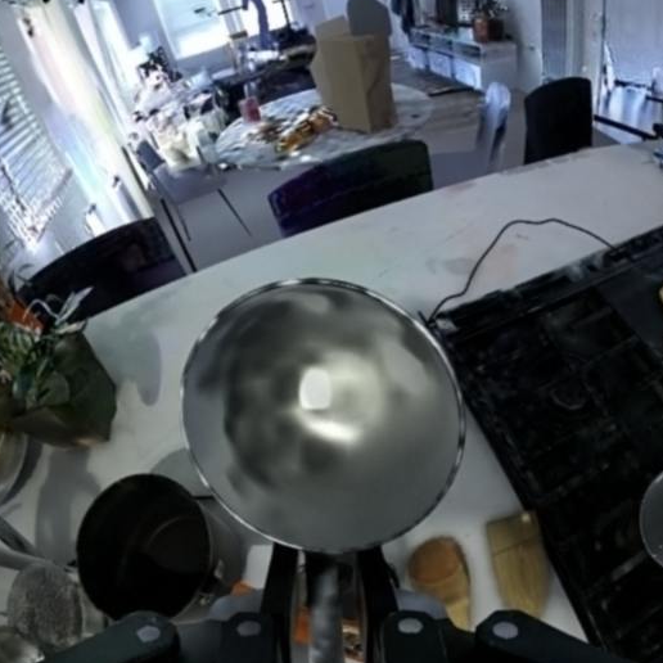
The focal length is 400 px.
How far from the camera would you say the black stovetop located at x=485, y=404 is in millimetres? Format: JSON -> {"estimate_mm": 463}
How far from the camera would you say the potted plant located at x=62, y=398 is in millimetres? Format: JSON -> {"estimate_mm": 409}
How far from the camera would you say the wooden spatula located at x=522, y=592 is in millimetres? Format: JSON -> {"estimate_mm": 322}
How far from the camera would you say the spot at pixel x=343, y=323 is in millimetres? Format: JSON -> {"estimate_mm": 119}
How far from the camera would you say the griddle plate located at x=625, y=297 is in millimetres? Format: JSON -> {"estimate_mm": 503}
How far from the camera would you say the spot at pixel x=528, y=384 is in millimetres? Format: JSON -> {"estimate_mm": 497}
Compute the depth of the spot at pixel x=294, y=574 in camera coordinates. Use millimetres. Format: JSON -> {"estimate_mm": 87}
